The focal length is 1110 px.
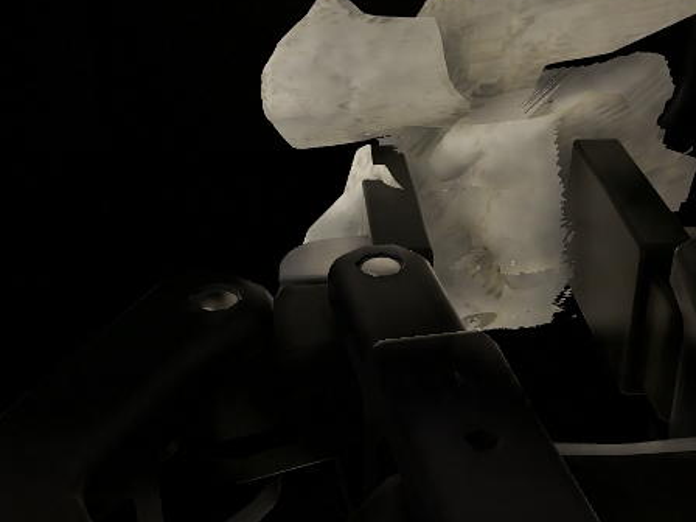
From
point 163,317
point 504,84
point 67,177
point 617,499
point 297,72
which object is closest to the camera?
point 617,499

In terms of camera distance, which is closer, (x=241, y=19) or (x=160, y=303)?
(x=160, y=303)

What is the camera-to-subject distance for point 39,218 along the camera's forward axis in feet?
0.796

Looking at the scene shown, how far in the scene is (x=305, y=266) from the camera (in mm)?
136

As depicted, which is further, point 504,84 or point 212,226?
point 212,226

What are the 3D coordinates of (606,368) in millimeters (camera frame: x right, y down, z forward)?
(53, 22, 230)

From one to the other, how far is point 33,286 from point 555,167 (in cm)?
11.9

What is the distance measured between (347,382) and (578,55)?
6.7cm

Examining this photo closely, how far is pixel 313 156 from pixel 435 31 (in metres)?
0.175

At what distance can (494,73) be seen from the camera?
0.531 feet

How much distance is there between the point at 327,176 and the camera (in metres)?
0.309

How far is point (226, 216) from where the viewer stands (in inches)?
11.36

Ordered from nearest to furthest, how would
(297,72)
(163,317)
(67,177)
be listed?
(163,317) < (297,72) < (67,177)

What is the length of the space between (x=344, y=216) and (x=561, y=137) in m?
0.035

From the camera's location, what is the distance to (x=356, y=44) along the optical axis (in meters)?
0.140

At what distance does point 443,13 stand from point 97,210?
0.142m

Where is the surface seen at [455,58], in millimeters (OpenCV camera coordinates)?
(16, -29, 162)

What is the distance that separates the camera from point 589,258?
158 millimetres

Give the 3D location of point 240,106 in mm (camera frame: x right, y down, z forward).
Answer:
(-30, -43, 310)

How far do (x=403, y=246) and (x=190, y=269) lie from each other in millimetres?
138

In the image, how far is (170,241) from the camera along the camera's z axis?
0.909ft

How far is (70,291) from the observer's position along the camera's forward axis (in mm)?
242

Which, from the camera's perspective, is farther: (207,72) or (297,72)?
(207,72)
